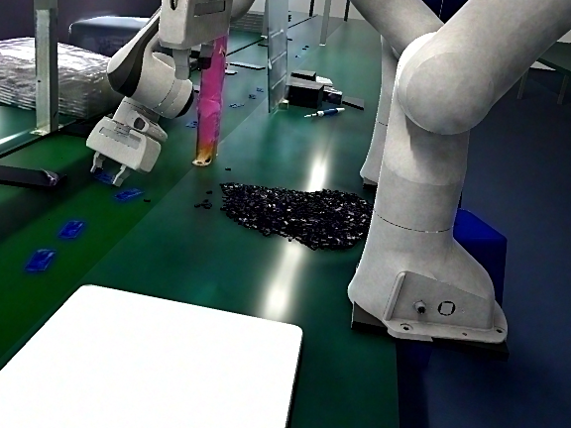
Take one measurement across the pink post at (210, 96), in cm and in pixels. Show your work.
Actual span ≈ 5.6 cm
Edges: (198, 95), (221, 97)
Apparent span = √((221 - 198)² + (97 - 95)²) = 23 px
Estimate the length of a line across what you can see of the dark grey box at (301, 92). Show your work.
Actual span ≈ 15.7 cm
Edges: (284, 89), (323, 97)
Apparent span = √((323 - 284)² + (97 - 89)²) = 40 px
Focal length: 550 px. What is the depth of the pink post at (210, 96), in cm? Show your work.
Distance = focal length × actual span / apparent span = 550 × 5.6 / 23 = 133.9 cm
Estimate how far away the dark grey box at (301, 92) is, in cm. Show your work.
Distance = focal length × actual span / apparent span = 550 × 15.7 / 40 = 215.9 cm
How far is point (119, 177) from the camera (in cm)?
114.8
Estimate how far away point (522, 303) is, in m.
2.17
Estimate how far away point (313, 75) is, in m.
2.29
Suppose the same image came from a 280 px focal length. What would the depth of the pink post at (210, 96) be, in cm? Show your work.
Distance = focal length × actual span / apparent span = 280 × 5.6 / 23 = 68.2 cm
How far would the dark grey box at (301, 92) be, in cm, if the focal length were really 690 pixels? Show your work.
Distance = focal length × actual span / apparent span = 690 × 15.7 / 40 = 270.8 cm
